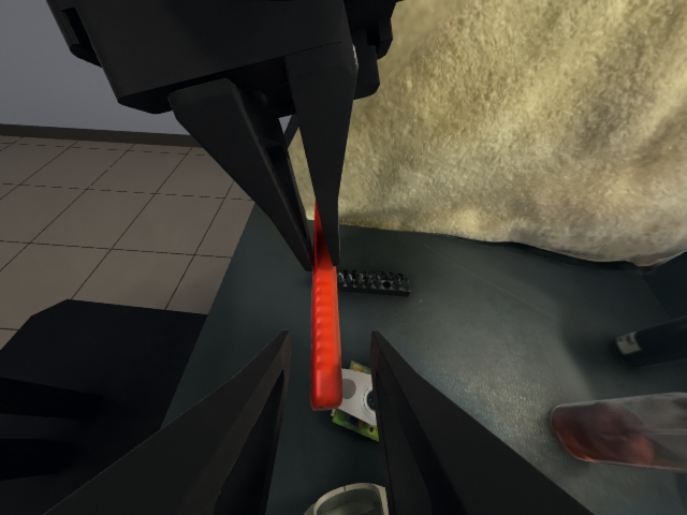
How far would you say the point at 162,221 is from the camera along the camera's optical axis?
128.3 centimetres

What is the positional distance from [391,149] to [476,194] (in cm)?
10.0

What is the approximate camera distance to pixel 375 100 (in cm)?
19.8

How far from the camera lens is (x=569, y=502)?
35 mm

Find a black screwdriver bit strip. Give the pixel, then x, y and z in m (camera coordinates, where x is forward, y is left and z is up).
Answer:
[363, 283], at (0.224, -0.018, -0.024)

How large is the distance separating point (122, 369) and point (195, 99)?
0.84 m

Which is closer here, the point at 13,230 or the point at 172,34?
the point at 172,34

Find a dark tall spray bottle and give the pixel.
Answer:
(668, 337)

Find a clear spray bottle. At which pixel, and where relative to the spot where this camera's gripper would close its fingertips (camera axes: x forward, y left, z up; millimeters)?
(657, 429), offset (10, -149, -44)

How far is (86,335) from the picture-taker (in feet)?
2.27

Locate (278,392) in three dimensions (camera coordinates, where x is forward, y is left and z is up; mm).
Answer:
(88, 23, -47)

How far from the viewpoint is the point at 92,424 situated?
572 millimetres

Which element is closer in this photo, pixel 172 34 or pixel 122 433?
pixel 172 34

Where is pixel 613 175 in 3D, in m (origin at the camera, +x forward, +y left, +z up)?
(0.193, -0.210, 0.064)

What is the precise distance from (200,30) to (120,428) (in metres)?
0.82

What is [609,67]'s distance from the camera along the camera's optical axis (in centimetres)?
16.3

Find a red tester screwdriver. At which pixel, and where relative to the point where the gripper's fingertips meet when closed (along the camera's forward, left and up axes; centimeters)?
(326, 348), offset (-0.5, 0.1, -0.1)

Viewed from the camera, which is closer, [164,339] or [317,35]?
[317,35]

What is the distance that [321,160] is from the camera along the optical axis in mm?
85

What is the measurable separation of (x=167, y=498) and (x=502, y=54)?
25.1cm

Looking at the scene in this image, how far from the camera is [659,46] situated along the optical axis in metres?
0.15
